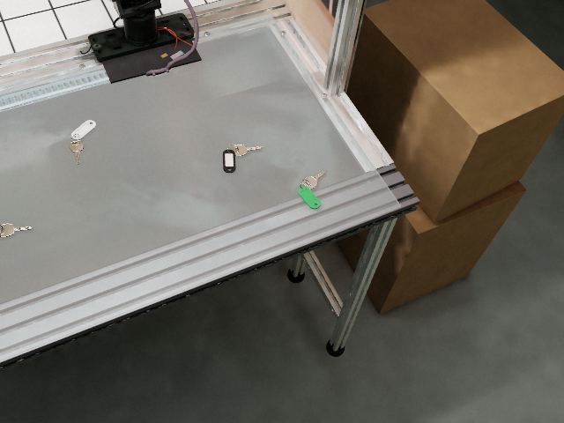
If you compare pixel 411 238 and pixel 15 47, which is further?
pixel 411 238

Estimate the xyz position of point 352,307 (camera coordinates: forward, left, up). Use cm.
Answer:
(147.9, -16.5, -22.6)

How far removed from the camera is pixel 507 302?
1.87 metres

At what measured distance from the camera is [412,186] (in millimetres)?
1469

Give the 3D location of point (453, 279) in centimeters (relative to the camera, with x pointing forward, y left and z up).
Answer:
(187.0, -51.1, -20.4)

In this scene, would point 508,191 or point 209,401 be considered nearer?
point 508,191

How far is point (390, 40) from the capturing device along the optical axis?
52.00 inches

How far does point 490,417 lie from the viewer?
65.89 inches

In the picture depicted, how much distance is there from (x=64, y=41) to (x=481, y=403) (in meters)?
1.37

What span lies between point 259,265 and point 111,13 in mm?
652

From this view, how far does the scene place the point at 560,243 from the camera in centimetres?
199.7

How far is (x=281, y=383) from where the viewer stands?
1.68 m

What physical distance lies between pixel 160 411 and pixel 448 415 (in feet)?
2.48

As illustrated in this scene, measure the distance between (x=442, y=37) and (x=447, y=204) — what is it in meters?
0.36

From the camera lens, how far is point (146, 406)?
1.62m

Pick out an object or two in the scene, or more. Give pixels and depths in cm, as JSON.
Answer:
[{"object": "key", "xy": [312, 199], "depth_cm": 106.2}]

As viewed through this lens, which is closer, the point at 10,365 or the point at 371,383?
the point at 10,365

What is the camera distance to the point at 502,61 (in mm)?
1310
